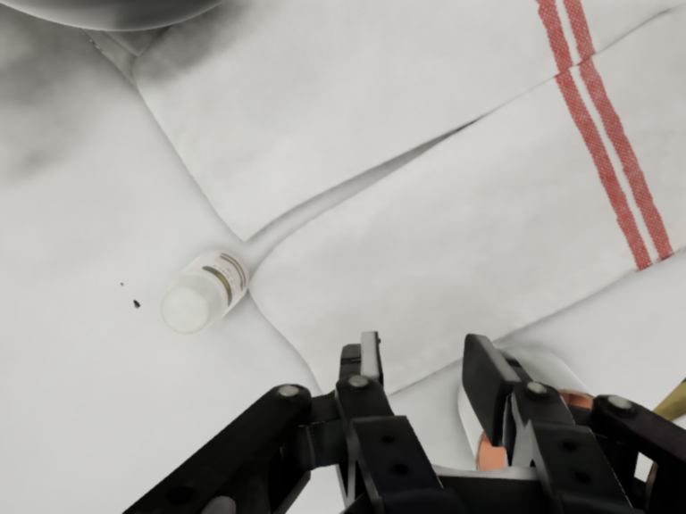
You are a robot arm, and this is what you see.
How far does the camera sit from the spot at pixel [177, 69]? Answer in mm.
Relative to the camera, the spot at pixel [177, 69] sits at a depth of 278 millimeters.
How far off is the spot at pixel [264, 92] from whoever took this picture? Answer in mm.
From the viewpoint of this photo, the spot at pixel [264, 92] is 279 millimeters away.
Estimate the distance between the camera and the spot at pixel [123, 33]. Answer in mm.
From the look of it, the spot at pixel [123, 33] is 276 millimeters from the camera.
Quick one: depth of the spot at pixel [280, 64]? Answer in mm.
The range from the camera to the spot at pixel [280, 64] is 275 millimeters.
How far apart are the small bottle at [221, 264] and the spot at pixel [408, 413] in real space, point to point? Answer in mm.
The distance separating the small bottle at [221, 264] and the spot at pixel [408, 413] is roughly 185 millimeters.
